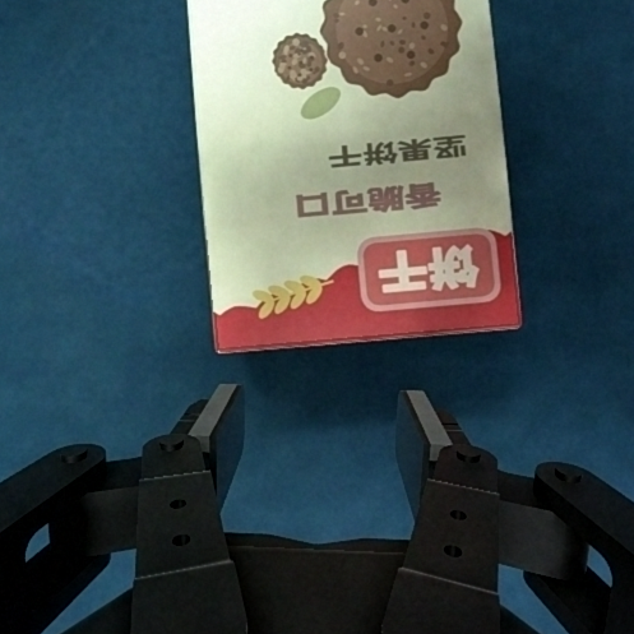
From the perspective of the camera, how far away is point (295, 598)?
7.1 centimetres

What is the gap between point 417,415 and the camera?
0.435ft

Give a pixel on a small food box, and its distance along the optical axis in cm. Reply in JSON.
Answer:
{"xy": [370, 216], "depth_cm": 16.4}

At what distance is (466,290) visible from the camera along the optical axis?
16.3cm

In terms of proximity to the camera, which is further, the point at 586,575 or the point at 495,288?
the point at 495,288

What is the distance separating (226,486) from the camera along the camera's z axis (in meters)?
0.132

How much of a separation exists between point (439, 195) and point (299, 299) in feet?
0.185

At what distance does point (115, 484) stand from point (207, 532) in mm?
39

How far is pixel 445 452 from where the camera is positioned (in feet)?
0.366

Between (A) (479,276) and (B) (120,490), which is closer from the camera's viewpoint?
(B) (120,490)

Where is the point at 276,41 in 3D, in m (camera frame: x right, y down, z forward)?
(-0.014, -0.091, 0.165)

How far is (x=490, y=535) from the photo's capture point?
0.250ft

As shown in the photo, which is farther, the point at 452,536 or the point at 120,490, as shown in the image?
the point at 120,490

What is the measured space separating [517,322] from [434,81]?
0.272 feet

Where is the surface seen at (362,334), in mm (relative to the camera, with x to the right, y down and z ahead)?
(15, 6, 164)

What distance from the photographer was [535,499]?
10.4cm

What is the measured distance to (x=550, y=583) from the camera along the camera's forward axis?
102 millimetres

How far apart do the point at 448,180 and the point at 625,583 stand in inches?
4.67
